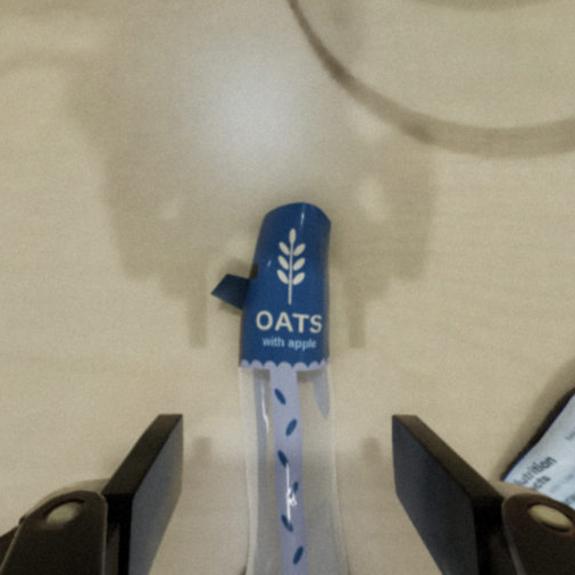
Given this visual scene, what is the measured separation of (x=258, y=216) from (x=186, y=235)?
0.03 m

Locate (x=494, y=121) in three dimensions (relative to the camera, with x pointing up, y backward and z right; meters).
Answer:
(0.080, -0.147, 0.097)

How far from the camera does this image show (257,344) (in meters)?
0.13

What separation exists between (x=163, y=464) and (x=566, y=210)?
18.6cm

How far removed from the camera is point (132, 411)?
0.462ft

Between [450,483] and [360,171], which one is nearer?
[450,483]

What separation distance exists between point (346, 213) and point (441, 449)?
0.308 ft

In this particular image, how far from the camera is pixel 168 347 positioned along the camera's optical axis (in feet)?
0.46

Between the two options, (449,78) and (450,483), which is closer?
(450,483)

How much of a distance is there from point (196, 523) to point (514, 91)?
237 millimetres

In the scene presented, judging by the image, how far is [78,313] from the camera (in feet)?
0.45

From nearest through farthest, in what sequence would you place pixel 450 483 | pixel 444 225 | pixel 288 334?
pixel 450 483, pixel 288 334, pixel 444 225

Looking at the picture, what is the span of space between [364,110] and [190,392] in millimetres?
149

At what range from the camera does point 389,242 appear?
14.6 centimetres

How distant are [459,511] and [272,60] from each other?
0.17 m

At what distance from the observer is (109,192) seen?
136 mm

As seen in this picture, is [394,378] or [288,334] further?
[394,378]

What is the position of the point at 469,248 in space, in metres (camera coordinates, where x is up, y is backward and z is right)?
(0.020, -0.149, 0.080)

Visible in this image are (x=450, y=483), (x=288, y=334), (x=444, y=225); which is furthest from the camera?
(x=444, y=225)

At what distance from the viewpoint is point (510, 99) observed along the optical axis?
0.15 meters

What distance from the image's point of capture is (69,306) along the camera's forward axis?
0.14 m

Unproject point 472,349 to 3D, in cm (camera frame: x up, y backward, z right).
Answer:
(-2.3, -15.0, 7.8)

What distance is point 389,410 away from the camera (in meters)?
0.15
